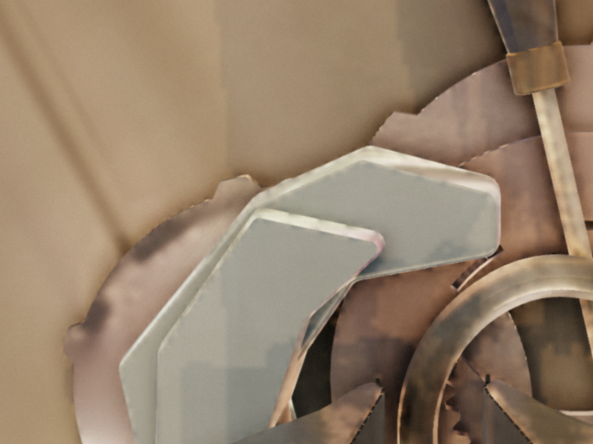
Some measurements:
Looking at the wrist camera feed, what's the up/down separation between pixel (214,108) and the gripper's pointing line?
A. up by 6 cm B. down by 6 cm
A

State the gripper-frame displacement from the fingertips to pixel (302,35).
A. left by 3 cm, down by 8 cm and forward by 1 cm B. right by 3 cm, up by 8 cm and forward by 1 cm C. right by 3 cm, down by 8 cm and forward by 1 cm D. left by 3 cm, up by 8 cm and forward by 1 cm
D

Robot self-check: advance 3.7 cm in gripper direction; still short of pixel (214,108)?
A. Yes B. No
B

